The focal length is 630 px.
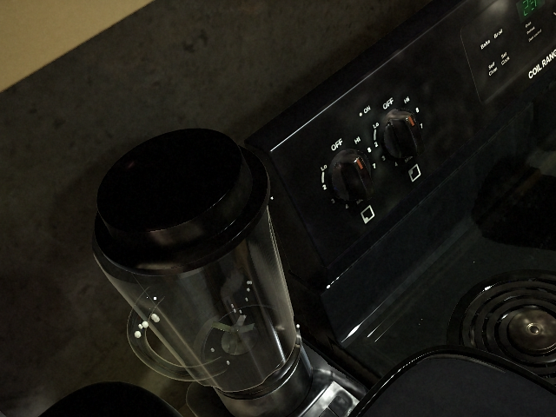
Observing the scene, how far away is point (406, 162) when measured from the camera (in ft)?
2.137

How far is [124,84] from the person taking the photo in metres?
0.554

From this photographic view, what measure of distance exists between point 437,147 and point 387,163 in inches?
2.88

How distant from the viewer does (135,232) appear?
17.94 inches

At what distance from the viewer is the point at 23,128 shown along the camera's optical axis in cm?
51.0

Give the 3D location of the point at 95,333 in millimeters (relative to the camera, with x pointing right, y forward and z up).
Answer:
(-187, 647, -128)

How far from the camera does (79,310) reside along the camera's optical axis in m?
0.622

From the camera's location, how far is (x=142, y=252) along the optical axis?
470mm

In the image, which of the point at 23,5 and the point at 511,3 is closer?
the point at 23,5

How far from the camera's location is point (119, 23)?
0.528 metres

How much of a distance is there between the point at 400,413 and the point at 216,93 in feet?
1.216

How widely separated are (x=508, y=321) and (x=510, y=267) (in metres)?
0.086

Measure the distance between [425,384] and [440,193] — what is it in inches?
16.07

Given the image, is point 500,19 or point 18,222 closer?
point 18,222

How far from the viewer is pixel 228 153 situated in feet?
1.622

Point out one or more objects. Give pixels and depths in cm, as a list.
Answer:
- stove knob (399, 131): 62.0 cm
- blender jar lid (184, 194): 47.1 cm

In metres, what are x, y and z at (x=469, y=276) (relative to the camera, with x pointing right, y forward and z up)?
(0.231, 0.761, -0.082)

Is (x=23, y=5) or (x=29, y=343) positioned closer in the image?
(x=23, y=5)
